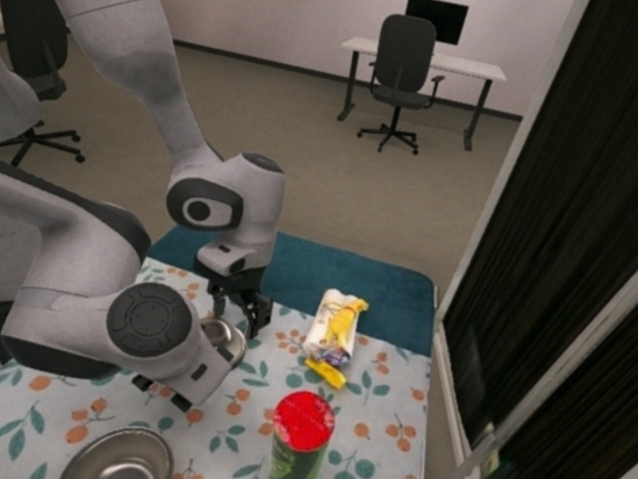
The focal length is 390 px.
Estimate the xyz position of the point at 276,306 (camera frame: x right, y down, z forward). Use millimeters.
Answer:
(-91, 145, 836)

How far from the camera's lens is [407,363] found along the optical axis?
29.66 inches

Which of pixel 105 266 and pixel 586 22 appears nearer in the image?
pixel 105 266

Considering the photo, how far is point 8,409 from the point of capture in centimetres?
59.4

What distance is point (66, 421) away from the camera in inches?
23.23

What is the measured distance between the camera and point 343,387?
0.692 m

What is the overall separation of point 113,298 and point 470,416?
3.741 feet

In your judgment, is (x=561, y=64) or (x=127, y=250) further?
(x=561, y=64)

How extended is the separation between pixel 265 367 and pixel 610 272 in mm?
703

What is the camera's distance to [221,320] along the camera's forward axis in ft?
2.393

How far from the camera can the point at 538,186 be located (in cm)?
101.2

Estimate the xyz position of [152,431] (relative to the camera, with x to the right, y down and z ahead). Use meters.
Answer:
(-0.232, 0.271, 0.547)

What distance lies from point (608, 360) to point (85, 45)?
974 millimetres

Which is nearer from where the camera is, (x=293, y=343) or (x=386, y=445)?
(x=386, y=445)

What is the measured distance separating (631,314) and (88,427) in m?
0.947

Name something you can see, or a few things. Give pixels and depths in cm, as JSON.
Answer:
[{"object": "steel bowl", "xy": [128, 472], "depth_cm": 54.0}, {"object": "yellow rubber chicken", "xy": [338, 328], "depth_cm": 72.2}]

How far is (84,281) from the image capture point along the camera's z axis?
386mm

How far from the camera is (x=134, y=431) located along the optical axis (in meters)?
0.545
